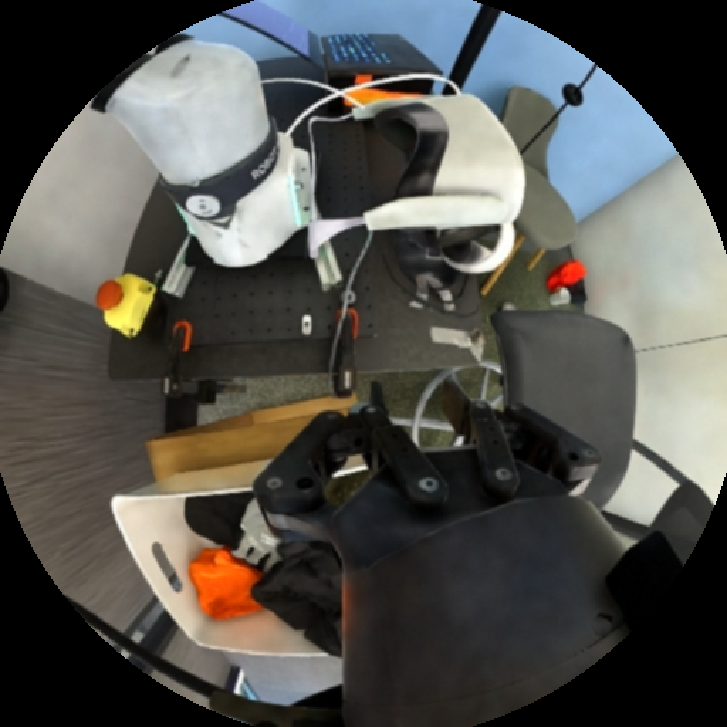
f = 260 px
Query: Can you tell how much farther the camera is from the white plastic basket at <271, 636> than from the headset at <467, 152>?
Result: Around 0.084 m deeper.
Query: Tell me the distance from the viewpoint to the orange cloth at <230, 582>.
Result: That's 0.288 m.
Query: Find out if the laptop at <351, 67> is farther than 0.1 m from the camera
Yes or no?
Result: Yes.
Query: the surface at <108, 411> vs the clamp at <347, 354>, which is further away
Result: That's the surface at <108, 411>.
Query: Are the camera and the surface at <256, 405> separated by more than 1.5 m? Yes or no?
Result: No.
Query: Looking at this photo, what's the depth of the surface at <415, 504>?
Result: 0.067 m from the camera.
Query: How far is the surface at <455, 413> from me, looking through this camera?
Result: It's about 0.144 m away.
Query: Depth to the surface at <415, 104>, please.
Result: Roughly 0.162 m.
